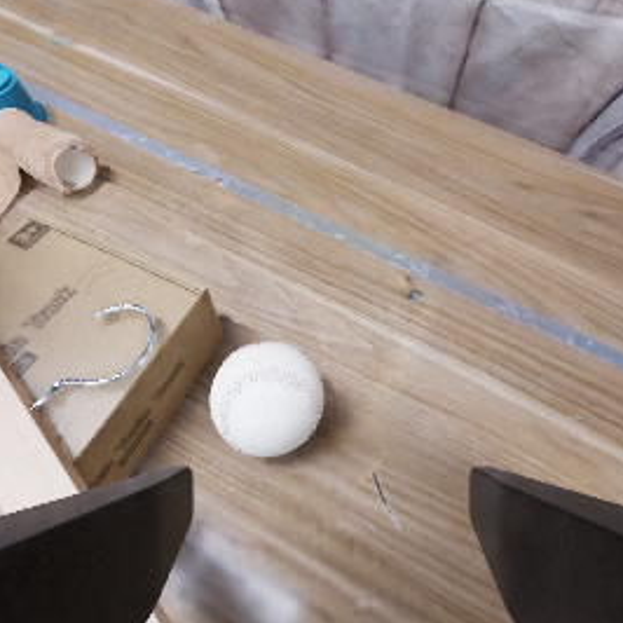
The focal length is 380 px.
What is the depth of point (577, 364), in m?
0.33
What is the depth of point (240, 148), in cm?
42.0
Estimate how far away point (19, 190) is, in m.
0.36
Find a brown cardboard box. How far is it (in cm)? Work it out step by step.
Location: (62, 284)
Edge pixels: (32, 212), (168, 420)
Size in the image = √((168 - 32)² + (420 - 212)²) = 249 px
Real size ≈ 17.3 cm
Depth = focal length · real size / size in the image = 380 · 17.3 / 249 = 26.4 cm
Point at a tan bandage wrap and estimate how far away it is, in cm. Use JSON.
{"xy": [26, 141], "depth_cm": 33.4}
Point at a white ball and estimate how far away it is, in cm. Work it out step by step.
Location: (247, 392)
Edge pixels: (267, 342), (267, 456)
Size in the image = 456 - 342 = 114 px
Real size ≈ 6.8 cm
Depth = focal length · real size / size in the image = 380 · 6.8 / 114 = 22.7 cm
